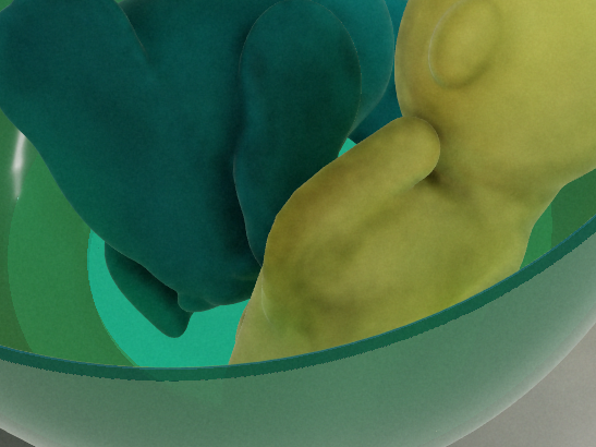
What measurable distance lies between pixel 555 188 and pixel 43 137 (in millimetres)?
82

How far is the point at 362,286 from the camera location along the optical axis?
0.395m

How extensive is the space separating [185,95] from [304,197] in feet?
0.122

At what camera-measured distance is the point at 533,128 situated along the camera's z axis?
39.8 cm

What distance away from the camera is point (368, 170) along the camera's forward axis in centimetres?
39.1

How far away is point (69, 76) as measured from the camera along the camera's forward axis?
0.430 meters

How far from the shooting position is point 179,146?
0.420m

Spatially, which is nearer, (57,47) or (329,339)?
(329,339)

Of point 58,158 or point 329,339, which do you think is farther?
point 58,158

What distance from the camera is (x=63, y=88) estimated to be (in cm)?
43.3

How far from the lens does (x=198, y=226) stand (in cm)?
42.7

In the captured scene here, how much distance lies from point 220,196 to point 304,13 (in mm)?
30

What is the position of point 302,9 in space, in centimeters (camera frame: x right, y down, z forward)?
(0.1, -3.2, 42.7)

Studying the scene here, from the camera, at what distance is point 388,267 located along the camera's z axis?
0.396m

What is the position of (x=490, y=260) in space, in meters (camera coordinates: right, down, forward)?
(0.028, 0.005, 0.414)

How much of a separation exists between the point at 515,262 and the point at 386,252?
3.5cm

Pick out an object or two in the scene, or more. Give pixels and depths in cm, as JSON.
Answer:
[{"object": "yellow toy", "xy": [521, 88], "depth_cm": 39.4}]
